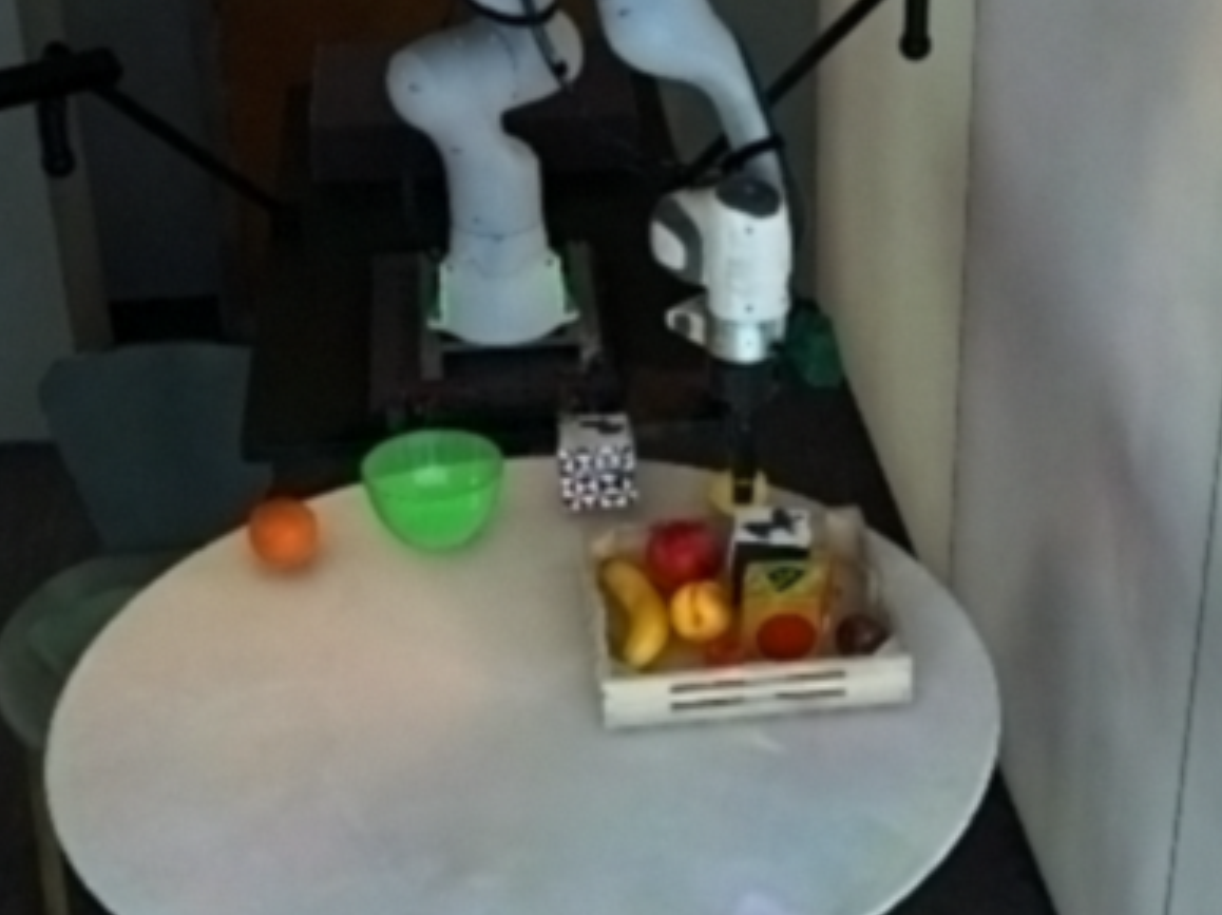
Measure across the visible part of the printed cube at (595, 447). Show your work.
Real span ≈ 10.4 cm
Edge pixels: (593, 414), (599, 505)
Span in pixels = √((599 - 593)² + (505 - 414)²) = 91 px
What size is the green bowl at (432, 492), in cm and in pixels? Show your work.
Real span ≈ 14.1 cm
Edge pixels: (364, 489), (499, 489)
Span in pixels = 499 - 364 = 135 px
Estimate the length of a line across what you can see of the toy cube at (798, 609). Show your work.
Real span ≈ 8.2 cm
Edge pixels: (744, 609), (828, 609)
Span in pixels = 828 - 744 = 84 px
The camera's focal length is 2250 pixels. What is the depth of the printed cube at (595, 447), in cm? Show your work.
Depth = focal length × real span / span in pixels = 2250 × 10.4 / 91 = 257.1 cm
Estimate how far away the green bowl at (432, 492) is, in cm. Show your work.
Depth = focal length × real span / span in pixels = 2250 × 14.1 / 135 = 235.0 cm
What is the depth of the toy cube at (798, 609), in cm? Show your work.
Depth = focal length × real span / span in pixels = 2250 × 8.2 / 84 = 219.6 cm
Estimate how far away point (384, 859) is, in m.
1.99
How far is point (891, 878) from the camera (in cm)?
197.9
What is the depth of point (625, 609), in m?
2.33
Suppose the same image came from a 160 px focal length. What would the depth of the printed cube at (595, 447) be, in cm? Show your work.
Depth = focal length × real span / span in pixels = 160 × 10.4 / 91 = 18.3 cm
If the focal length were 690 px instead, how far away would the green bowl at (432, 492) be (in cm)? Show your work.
Depth = focal length × real span / span in pixels = 690 × 14.1 / 135 = 72.1 cm
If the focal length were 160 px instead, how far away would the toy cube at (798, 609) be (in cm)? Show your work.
Depth = focal length × real span / span in pixels = 160 × 8.2 / 84 = 15.6 cm
